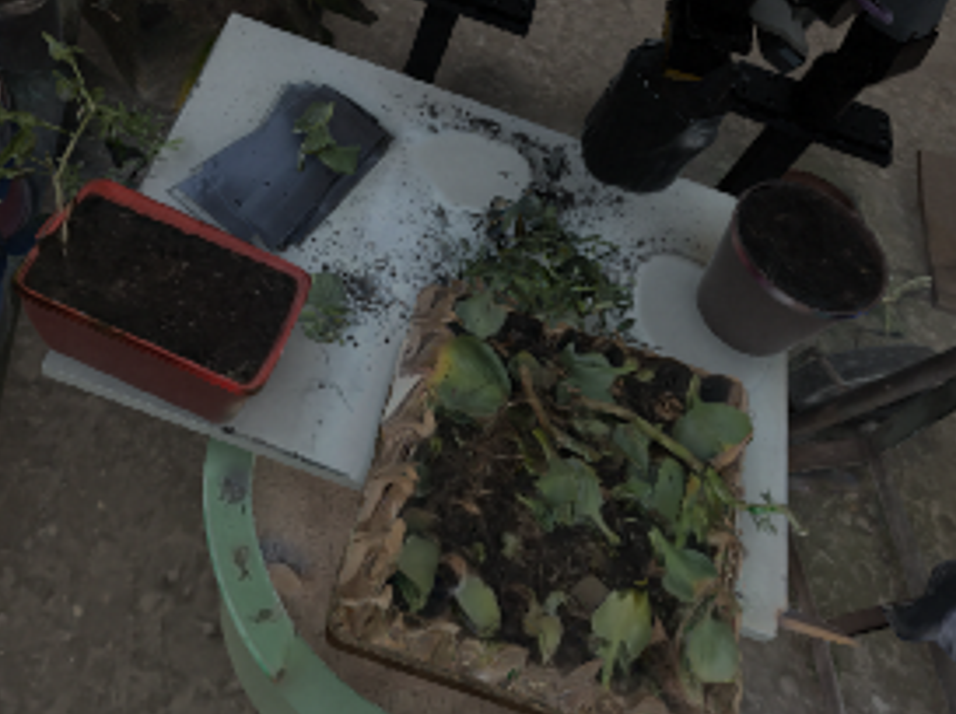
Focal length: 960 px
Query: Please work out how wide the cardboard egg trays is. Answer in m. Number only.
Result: 0.298
